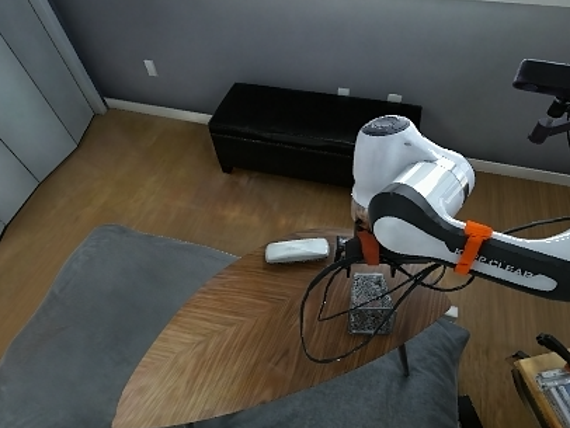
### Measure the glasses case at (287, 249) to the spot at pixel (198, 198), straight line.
1.58 m

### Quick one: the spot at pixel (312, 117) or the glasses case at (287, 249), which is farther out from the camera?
the spot at pixel (312, 117)

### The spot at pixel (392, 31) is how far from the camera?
1.90 m

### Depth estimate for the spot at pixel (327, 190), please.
2.36 m

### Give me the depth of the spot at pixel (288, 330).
0.80 m

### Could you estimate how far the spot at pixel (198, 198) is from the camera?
2.37 m

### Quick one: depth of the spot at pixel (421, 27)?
1.84 m

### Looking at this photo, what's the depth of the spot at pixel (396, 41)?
1.93 m

